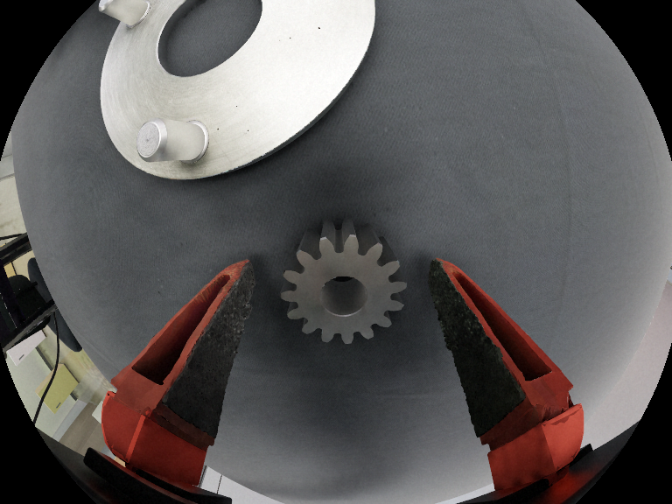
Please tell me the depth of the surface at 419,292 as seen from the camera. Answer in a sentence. That's 10.7 centimetres.
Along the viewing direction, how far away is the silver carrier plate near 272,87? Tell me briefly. Roughly 6.9 centimetres.
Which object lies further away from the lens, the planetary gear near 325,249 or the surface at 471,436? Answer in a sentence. The surface at 471,436 is further away.
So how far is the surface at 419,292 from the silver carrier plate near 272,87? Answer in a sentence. My estimate is 10.5 centimetres.
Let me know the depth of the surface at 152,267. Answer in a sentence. It's roughly 10.2 centimetres from the lens.
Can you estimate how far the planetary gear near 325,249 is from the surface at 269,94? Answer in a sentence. I'd say 5.9 centimetres.
